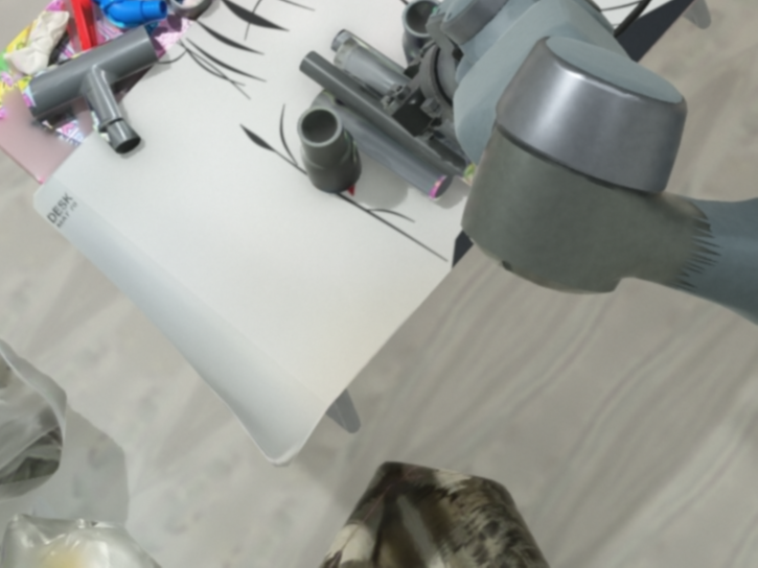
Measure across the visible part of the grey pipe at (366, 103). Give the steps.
True span ≈ 15.6 cm
Edge pixels: (303, 58), (461, 172)
Apparent span = √((461 - 303)² + (172 - 58)²) = 195 px
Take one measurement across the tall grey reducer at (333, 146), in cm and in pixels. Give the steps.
True span ≈ 4.3 cm
Edge pixels: (301, 158), (354, 140)
Apparent span = √((354 - 301)² + (158 - 140)²) = 56 px
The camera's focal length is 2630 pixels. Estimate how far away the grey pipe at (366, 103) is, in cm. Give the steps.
Depth = focal length × true span / apparent span = 2630 × 15.6 / 195 = 210.4 cm
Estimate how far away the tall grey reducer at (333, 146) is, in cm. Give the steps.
Depth = focal length × true span / apparent span = 2630 × 4.3 / 56 = 201.9 cm
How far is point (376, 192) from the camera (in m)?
2.028
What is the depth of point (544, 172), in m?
1.299
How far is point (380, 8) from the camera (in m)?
2.086
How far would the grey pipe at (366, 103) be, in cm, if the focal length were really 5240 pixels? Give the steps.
Depth = focal length × true span / apparent span = 5240 × 15.6 / 195 = 419.2 cm
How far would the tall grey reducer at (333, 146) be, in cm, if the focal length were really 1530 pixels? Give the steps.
Depth = focal length × true span / apparent span = 1530 × 4.3 / 56 = 117.5 cm
